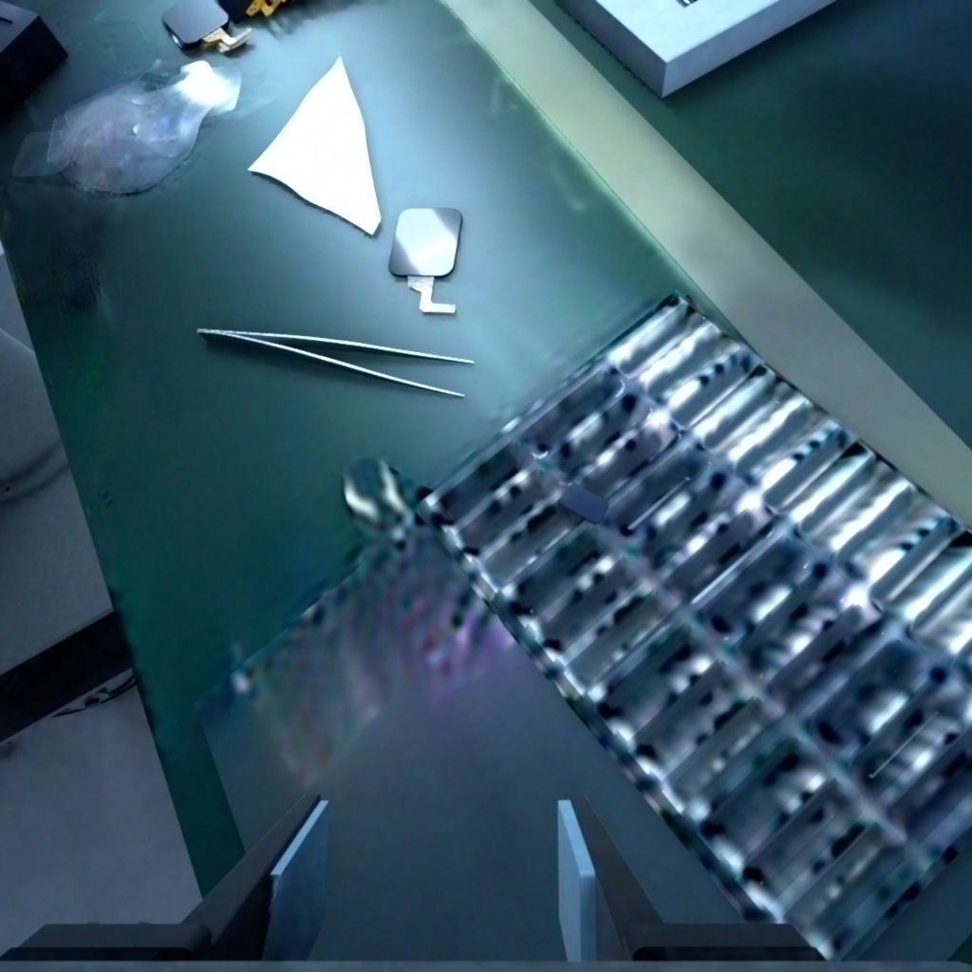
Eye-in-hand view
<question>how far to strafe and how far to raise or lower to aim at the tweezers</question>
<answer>Move 109 millimetres left and 184 millimetres up.</answer>
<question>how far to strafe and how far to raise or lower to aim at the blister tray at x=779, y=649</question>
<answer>Move 119 millimetres right and 42 millimetres up.</answer>
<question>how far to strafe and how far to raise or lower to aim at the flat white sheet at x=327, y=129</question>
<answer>Move 82 millimetres left and 323 millimetres up.</answer>
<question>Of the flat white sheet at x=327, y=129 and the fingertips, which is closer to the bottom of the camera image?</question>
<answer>The fingertips are nearer the bottom of the camera image than the flat white sheet at x=327, y=129.</answer>
